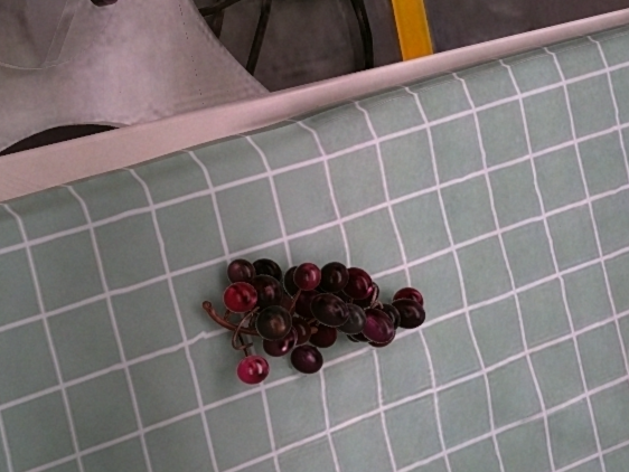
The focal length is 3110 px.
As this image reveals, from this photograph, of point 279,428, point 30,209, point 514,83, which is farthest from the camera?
point 514,83

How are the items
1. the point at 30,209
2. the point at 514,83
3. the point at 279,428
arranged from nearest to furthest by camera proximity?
the point at 30,209 → the point at 279,428 → the point at 514,83

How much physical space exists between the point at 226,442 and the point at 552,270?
31.6cm

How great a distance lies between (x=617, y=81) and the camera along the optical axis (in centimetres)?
202.6

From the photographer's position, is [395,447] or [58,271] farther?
[395,447]

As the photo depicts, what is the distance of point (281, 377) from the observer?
1760 mm

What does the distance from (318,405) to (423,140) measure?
191 mm

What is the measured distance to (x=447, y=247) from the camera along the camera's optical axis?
1.882 m

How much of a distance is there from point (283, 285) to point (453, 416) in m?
0.162

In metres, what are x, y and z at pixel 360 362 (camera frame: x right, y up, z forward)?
(0.027, -0.074, 1.808)

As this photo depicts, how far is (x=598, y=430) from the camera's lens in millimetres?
1968

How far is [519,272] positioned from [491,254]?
1.11 inches

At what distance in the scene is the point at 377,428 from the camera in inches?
71.68

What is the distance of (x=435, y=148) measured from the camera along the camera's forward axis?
1884 millimetres

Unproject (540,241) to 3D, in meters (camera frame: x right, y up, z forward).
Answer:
(0.141, -0.003, 1.951)

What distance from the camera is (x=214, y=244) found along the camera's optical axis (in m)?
1.739

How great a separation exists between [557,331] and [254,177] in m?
0.277

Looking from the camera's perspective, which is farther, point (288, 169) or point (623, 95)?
point (623, 95)

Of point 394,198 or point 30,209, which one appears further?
point 394,198

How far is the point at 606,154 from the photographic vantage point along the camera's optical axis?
2.010 m

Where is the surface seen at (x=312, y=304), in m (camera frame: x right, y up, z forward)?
(-0.001, -0.039, 1.744)

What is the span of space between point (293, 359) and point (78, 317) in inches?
6.16

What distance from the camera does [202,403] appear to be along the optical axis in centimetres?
171.6
